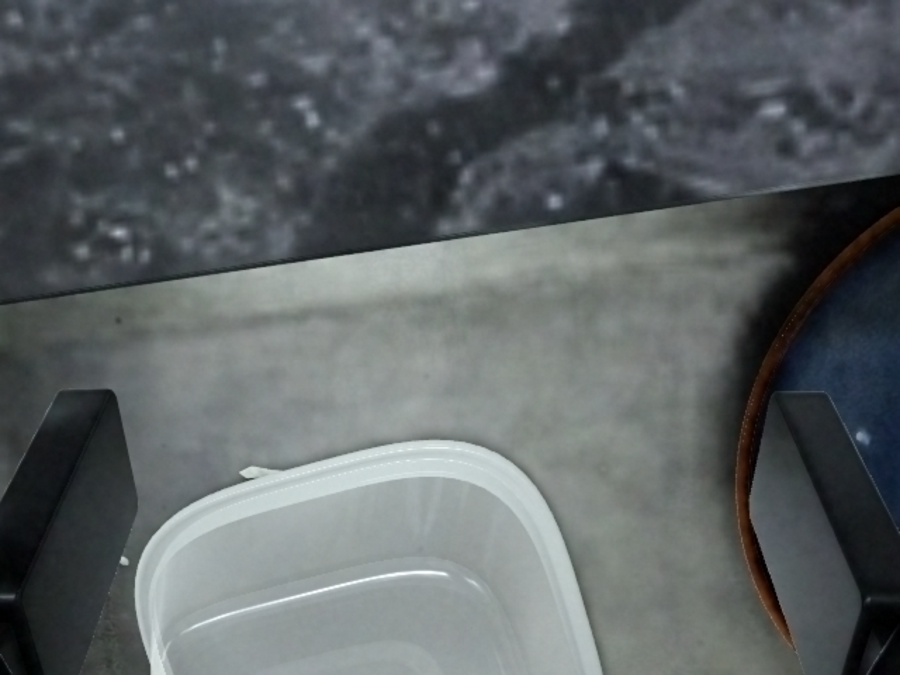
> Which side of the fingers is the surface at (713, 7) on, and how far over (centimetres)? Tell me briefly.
Just about 5.5 centimeters to the right.
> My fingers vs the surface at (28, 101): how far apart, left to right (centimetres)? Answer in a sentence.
My estimate is 9.0 centimeters to the left.
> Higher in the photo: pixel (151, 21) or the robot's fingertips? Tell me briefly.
In the photo, pixel (151, 21) appears higher than the robot's fingertips.
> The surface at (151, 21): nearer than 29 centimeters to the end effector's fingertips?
Yep.
